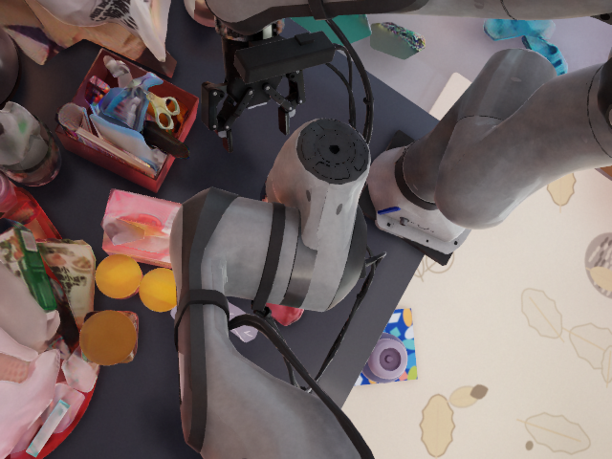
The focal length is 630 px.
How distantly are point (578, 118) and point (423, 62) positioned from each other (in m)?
1.476

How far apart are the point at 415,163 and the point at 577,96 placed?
0.333 m

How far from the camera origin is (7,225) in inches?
35.96

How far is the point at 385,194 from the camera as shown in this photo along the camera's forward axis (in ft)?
3.564

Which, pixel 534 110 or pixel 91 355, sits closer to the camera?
pixel 534 110

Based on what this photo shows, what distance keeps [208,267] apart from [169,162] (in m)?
0.528

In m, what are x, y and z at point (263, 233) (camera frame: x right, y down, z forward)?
(-0.038, 0.004, 0.566)

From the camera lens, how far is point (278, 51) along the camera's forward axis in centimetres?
74.6

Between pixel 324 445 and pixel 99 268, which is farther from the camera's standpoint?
pixel 99 268

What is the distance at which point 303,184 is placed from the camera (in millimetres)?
567

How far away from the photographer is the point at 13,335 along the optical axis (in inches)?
35.50

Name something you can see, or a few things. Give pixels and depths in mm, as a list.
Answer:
- beige food packet [76, 258]: 947 mm
- yellow scissors [160, 108]: 960 mm
- red box [94, 153]: 969 mm
- blue pouch [134, 104]: 954 mm

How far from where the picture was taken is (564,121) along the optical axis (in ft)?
2.180

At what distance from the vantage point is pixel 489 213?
77.8cm

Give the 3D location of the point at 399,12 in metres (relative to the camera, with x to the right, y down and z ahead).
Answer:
(0.082, -0.191, 0.556)

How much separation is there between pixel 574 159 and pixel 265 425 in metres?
0.463

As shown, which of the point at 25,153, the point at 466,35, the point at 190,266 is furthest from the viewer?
the point at 466,35

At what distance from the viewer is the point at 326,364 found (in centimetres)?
81.8
